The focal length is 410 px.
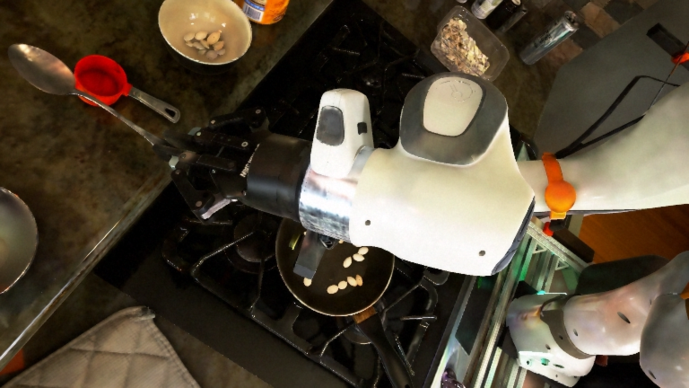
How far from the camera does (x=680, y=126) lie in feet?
1.083

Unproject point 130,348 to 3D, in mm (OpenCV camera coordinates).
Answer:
(-301, 217, 574)

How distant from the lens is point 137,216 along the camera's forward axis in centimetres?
49.8

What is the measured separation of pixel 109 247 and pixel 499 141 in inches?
17.25

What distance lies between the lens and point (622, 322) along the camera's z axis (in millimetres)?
709

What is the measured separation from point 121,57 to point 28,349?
1.327 feet

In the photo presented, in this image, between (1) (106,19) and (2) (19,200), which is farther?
(1) (106,19)

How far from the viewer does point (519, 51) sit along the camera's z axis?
1125 millimetres

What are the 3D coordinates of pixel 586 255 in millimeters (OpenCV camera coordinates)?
(638, 162, 1076)

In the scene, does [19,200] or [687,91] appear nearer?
[687,91]

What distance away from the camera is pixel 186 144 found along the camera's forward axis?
0.424 m

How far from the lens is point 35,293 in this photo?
1.395ft

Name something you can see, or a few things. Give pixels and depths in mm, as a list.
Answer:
- stove grate (245,307): 612 mm
- measuring cup (96,78): 502 mm
- silver spoon (47,69): 401 mm

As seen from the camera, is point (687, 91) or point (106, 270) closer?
point (687, 91)

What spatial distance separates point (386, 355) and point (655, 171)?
1.373 feet

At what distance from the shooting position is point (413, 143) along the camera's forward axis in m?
0.324

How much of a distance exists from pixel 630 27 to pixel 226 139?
1103mm

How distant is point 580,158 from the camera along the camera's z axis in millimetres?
420
